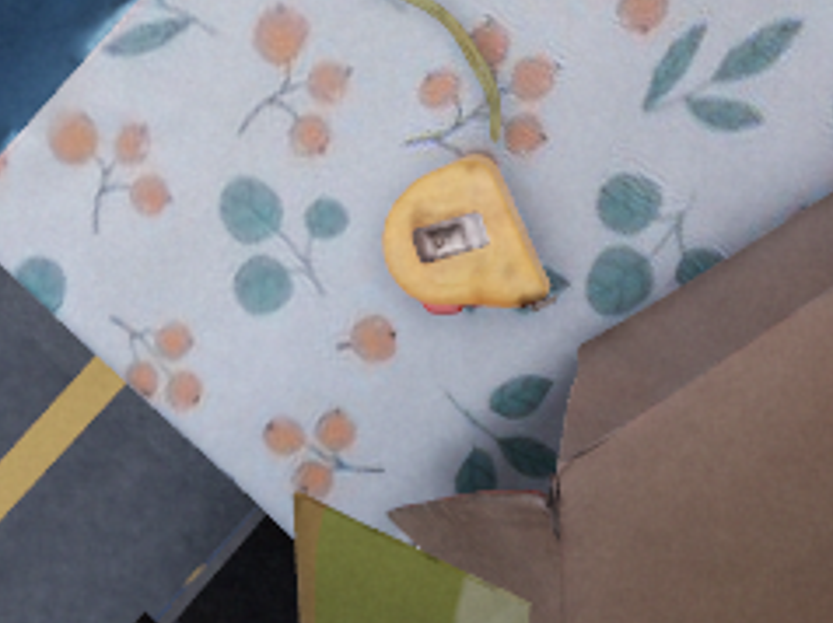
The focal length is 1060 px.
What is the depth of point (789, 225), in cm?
48.6
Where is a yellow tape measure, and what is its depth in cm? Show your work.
Pixel: (477, 253)
Edges: (423, 175), (485, 307)
Apparent size = √((485 − 423)² + (307 − 175)²) = 146 px
Real size ≈ 6.9 cm
Distance = focal length × real size / apparent size = 1060 × 6.9 / 146 = 50.1 cm
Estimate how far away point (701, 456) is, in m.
0.292
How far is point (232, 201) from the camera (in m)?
0.540
